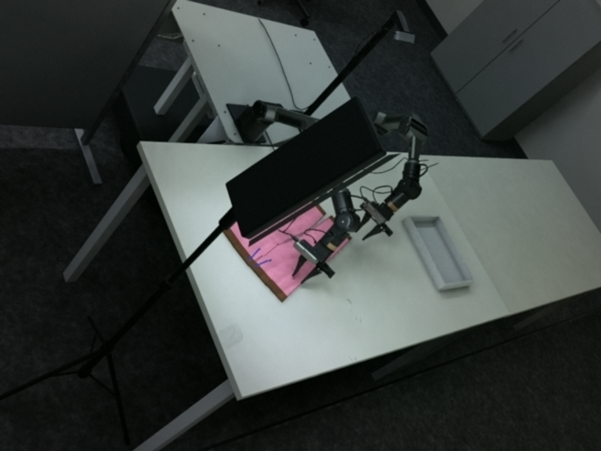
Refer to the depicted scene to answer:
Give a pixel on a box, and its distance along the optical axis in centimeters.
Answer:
(428, 234), 256.1 centimeters

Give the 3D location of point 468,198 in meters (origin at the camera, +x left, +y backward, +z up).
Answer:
(-0.764, -2.964, 0.122)

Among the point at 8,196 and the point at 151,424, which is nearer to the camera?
the point at 151,424

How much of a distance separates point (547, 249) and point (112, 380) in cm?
215.8

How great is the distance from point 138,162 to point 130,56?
49.6 centimetres

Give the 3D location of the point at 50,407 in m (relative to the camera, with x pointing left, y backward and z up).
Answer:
(0.803, -2.089, -0.586)

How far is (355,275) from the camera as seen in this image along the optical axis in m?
2.16

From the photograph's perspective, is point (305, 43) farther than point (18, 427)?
Yes

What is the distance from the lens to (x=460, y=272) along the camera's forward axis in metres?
2.55

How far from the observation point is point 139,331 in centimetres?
243.5

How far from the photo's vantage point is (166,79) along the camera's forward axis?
118.61 inches

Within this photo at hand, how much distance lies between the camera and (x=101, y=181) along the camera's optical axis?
8.818 feet

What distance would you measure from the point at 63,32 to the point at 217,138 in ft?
2.01

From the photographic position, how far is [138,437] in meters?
2.21

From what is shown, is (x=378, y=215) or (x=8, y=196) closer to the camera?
(x=378, y=215)

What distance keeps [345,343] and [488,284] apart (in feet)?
3.06

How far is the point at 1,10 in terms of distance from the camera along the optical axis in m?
1.98

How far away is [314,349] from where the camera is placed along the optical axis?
1861mm
